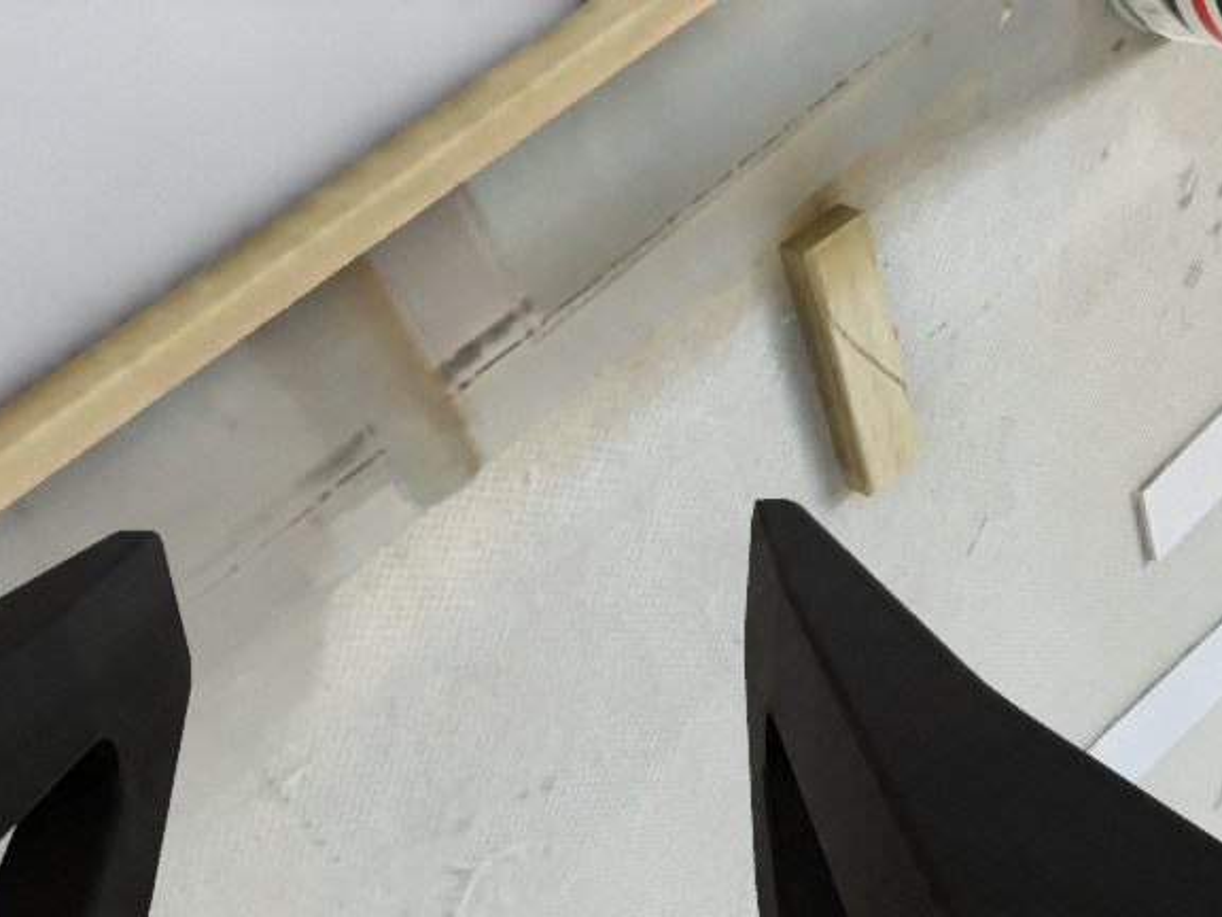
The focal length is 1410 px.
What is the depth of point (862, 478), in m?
0.269
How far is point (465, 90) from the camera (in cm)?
18.9
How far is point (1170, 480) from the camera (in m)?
0.343
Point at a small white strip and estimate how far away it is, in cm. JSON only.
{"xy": [1203, 478], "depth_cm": 35.2}
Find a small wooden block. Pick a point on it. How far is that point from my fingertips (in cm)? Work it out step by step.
Where the fingertips would meet: at (460, 588), depth: about 10.1 cm
Small wooden block: at (877, 408), depth: about 26.4 cm
Ahead = object depth - fingertip depth = 26.4 - 10.1 = 16.3 cm
Right of the fingertips: about 5.8 cm
Down from the fingertips: about -1.9 cm
Distance = sqrt(ahead^2 + right^2 + down^2) = sqrt(16.3^2 + 5.8^2 + (-1.9)^2) = 17.4 cm
